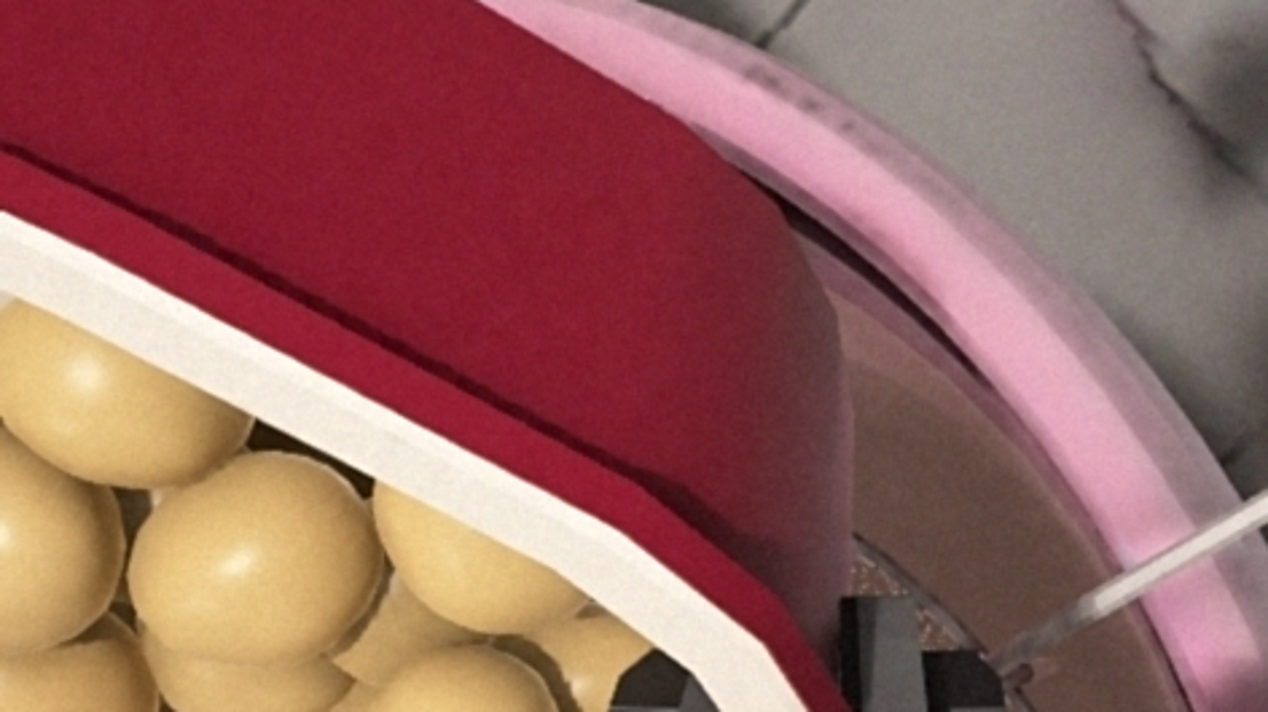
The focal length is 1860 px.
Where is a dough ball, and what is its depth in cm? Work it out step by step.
Pixel: (259, 568)
Opposite edges: (145, 624), (366, 507)
Apparent span = sqrt((366 - 145)^2 + (624 - 507)^2) = 250 px
Actual span ≈ 2.5 cm
Depth = focal length * actual span / apparent span = 1860 * 2.5 / 250 = 18.6 cm
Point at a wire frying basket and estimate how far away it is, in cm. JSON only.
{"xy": [1237, 525], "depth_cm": 23.6}
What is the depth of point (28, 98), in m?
0.12
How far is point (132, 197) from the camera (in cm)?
12.2
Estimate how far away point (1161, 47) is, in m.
1.17
